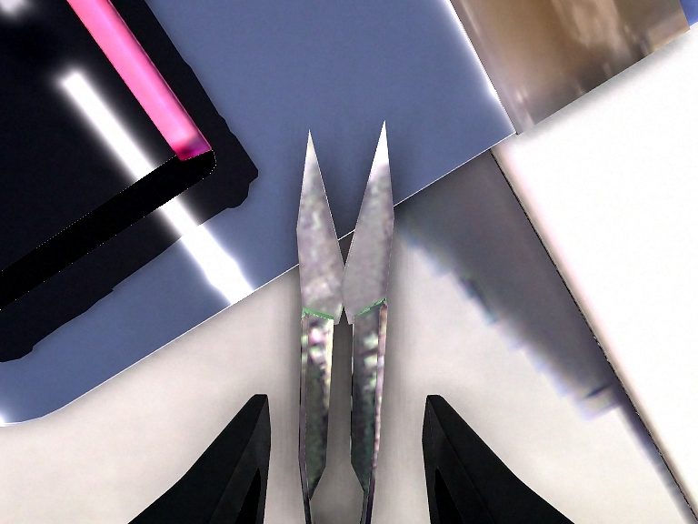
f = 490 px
Question: I need to know whether point (308,220) is less than 8 centimetres from the hand's fingertips. Yes or no?
Answer: Yes.

Question: Where is the black rectangular panel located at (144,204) left-right relative to the gripper fingers, and how far?
Answer: 4.3 centimetres left.

Question: In the wrist camera's image, what's the vertical gap between the black rectangular panel and the gripper's pointing direction?
Answer: 4.3 centimetres up.

Question: How far past the fingertips, in the pointing direction, is the metal snips?
Answer: ~1.4 centimetres.

Question: How much more forward travel do the fingers need to be level with the black rectangular panel?
Answer: ~1.8 centimetres.

Question: How far ahead of the fingertips, along the gripper's axis, is point (383,297)?
Answer: ~1.0 centimetres.

